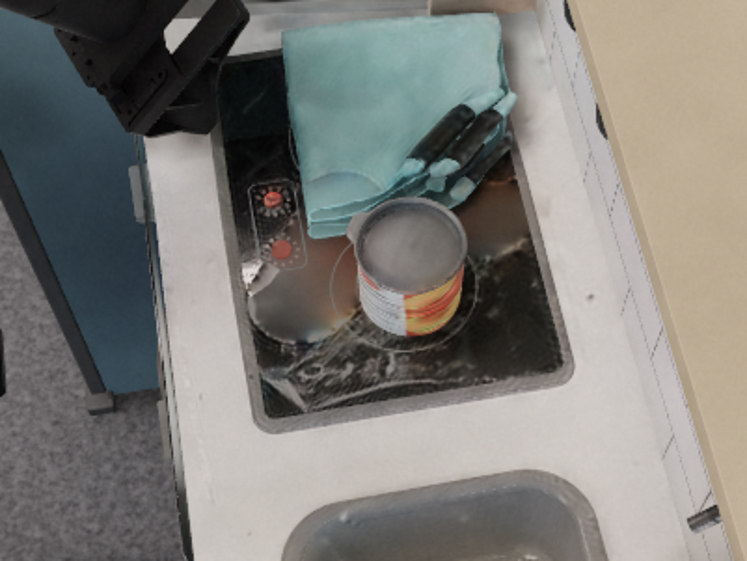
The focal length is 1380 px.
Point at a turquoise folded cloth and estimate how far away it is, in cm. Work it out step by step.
Pixel: (418, 77)
Opposite edges: (294, 135), (517, 100)
Size in pixels = sqrt((517 - 294)^2 + (135 - 100)^2) = 226 px
Physical size ≈ 14.5 cm
Depth = focal length * physical size / size in pixels = 1380 * 14.5 / 226 = 88.5 cm
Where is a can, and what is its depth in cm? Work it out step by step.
Pixel: (436, 304)
Opposite edges: (359, 300), (459, 300)
Size in pixels = 459 - 359 = 100 px
Physical size ≈ 6.0 cm
Depth = focal length * physical size / size in pixels = 1380 * 6.0 / 100 = 82.8 cm
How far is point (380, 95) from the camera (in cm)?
89.4
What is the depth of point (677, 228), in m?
0.370
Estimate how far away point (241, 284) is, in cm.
85.0
